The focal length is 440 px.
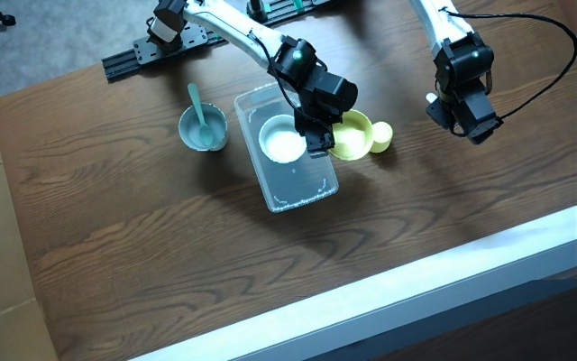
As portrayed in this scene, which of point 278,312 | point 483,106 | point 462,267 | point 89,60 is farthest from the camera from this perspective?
point 89,60

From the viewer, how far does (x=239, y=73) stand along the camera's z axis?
123.0 centimetres

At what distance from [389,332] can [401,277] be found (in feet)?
0.881

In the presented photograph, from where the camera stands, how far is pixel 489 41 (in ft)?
4.005

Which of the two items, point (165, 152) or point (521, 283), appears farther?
point (165, 152)

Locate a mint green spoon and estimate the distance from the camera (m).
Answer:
(205, 129), 1.110 m

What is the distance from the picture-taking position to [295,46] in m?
0.797

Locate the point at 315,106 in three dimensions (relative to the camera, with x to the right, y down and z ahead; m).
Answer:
(0.055, -0.147, 0.879)

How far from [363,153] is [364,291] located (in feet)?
1.029

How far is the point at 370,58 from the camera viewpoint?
1.225m

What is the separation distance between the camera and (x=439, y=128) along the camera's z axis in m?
1.200

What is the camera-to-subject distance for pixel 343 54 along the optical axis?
122.8 cm

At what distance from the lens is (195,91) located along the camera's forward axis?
1.068 metres

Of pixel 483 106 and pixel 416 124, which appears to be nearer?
pixel 483 106

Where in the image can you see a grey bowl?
[208,110]

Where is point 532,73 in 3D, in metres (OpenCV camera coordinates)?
(0.670, -0.294, 1.209)

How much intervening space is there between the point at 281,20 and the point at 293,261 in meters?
0.666

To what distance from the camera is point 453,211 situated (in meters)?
1.177

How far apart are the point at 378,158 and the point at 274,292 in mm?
456
